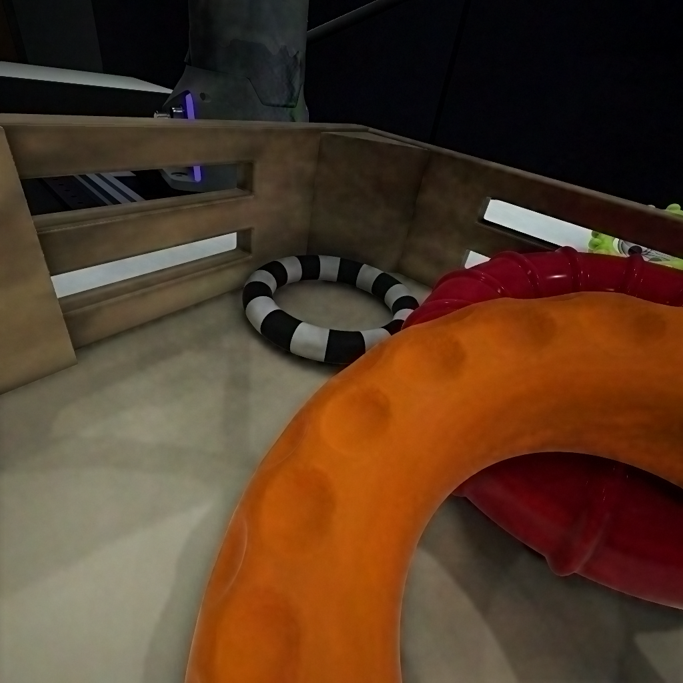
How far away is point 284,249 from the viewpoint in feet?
0.466

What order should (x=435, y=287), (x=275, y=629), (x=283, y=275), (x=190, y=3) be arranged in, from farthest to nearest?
(x=190, y=3)
(x=283, y=275)
(x=435, y=287)
(x=275, y=629)

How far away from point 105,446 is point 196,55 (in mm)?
405

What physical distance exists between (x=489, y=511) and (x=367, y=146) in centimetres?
12.2

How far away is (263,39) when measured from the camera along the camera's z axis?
12.94 inches

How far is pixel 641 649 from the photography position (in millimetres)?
62

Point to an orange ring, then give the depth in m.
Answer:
[502, 379], 0.044 m

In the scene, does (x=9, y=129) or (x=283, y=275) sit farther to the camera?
(x=283, y=275)

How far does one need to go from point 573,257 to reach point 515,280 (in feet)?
0.064

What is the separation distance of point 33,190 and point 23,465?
573mm

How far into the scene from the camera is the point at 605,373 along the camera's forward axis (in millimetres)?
43

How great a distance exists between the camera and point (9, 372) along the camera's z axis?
80 mm

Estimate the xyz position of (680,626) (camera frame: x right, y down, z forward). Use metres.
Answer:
(0.060, 0.051, 0.066)

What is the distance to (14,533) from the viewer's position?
6.0 centimetres

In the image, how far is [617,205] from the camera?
0.370 ft

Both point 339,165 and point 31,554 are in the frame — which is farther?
point 339,165

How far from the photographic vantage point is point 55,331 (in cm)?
8.4

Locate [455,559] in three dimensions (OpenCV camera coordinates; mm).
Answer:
(21, 40, 69)
